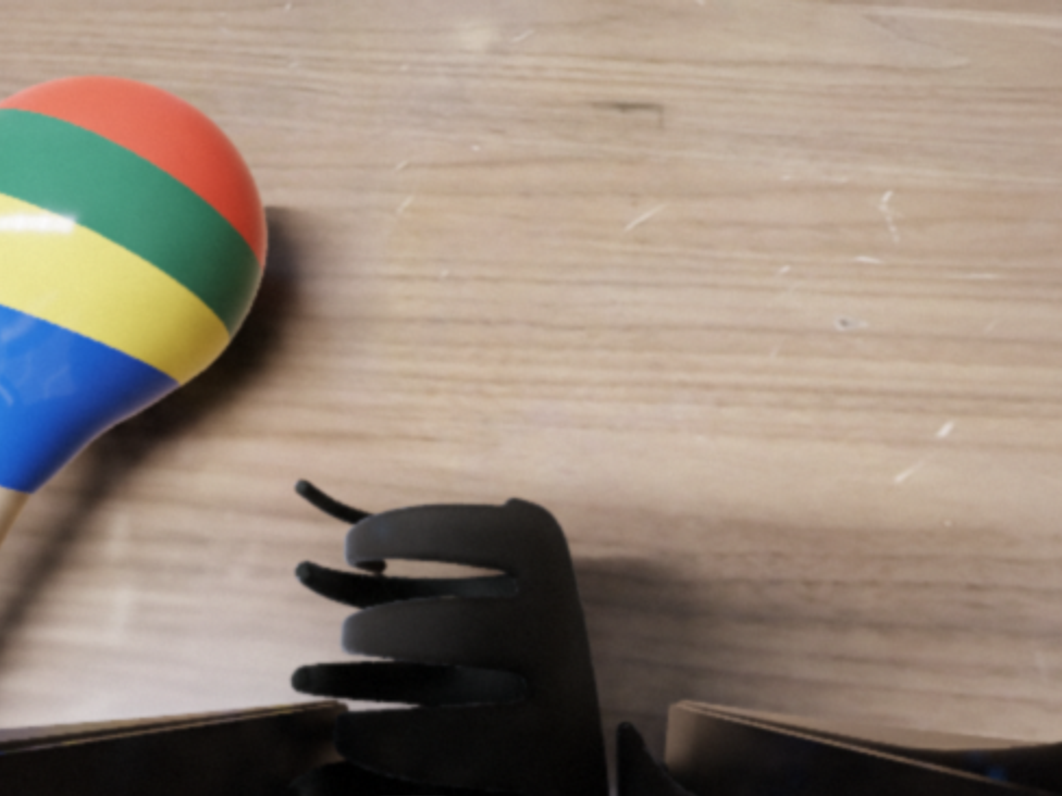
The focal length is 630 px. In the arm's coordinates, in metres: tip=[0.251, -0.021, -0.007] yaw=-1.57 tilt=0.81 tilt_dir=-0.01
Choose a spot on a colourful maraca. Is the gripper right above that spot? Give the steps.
Colourful maraca: pixel (64, 277)
Going straight down, the gripper lands at: (512, 728)
Error right in the image ≈ -0.079 m
Error up in the image ≈ 0.071 m
Image right, in the arm's axes = (cos(yaw), sin(yaw)) = (cos(-1.57), sin(-1.57)) = (0.001, -1.000)
Image up, in the arm's axes = (-sin(yaw), cos(yaw)) = (1.000, 0.001)
Move = error right × image right + error up × image up = -0.079 × (0.001, -1.000) + 0.071 × (1.000, 0.001) = (0.071, 0.079) m
New position = tip + move = (0.251, -0.021) + (0.071, 0.079) = (0.322, 0.058) m
Distance to move = √(0.071² + 0.079²) = 0.106 m
Lined up (within 0.02 m)? 0.106 ≥ 0.02, so no
